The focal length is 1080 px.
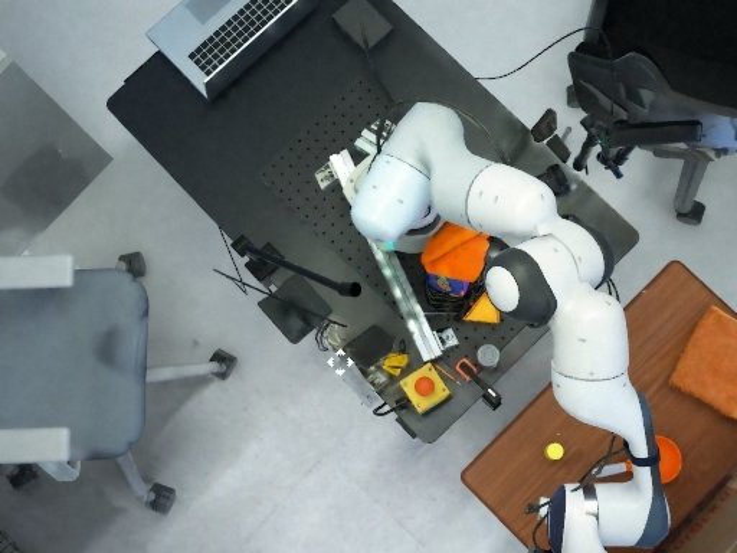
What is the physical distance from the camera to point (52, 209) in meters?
2.931

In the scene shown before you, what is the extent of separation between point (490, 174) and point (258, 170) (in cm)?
75.7

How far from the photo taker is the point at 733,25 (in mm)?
2474

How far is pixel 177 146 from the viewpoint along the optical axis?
227.3 cm

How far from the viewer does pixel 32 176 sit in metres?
2.715

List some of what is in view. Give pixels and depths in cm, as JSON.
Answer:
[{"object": "yellow emergency stop box", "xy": [421, 396], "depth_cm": 208.3}, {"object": "chair", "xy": [77, 393], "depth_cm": 238.4}]

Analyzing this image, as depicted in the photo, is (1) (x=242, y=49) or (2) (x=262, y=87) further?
(2) (x=262, y=87)

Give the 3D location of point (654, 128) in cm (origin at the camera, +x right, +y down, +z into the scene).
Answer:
(49.9, -25.8, 188.9)

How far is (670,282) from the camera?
2.101 meters

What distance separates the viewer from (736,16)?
8.129ft

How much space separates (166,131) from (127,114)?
0.094 meters

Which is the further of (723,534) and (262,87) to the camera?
(262,87)

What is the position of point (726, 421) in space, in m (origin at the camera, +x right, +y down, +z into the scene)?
(0.676, 0.274, 2.046)

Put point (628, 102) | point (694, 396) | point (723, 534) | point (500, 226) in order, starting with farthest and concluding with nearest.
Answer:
point (628, 102), point (694, 396), point (723, 534), point (500, 226)

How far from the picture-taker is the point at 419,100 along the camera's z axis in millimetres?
1746

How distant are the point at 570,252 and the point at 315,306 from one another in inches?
28.02

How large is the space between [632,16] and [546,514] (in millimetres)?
1271

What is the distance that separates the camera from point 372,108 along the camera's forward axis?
2246 millimetres
